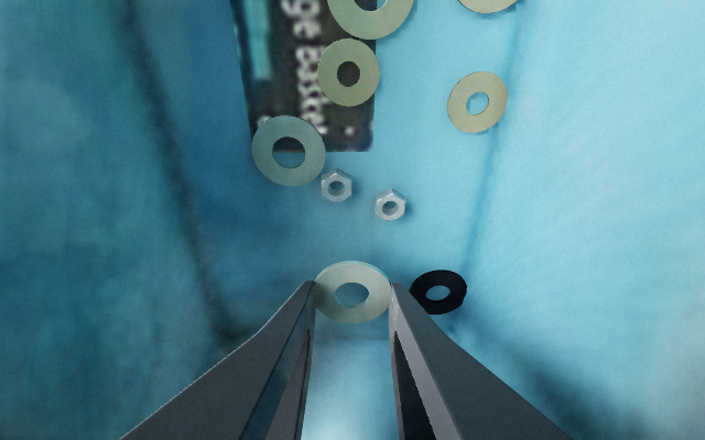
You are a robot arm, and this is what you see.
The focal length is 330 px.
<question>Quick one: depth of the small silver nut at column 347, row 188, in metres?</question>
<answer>0.107 m</answer>
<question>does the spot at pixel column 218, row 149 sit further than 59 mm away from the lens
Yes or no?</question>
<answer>Yes</answer>
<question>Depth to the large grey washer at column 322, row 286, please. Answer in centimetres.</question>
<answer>10.2 cm</answer>
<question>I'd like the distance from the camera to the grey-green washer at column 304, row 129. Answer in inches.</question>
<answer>3.9 in</answer>
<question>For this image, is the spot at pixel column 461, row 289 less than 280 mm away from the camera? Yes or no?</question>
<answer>Yes</answer>
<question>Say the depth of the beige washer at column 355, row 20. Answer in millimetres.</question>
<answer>85 mm</answer>
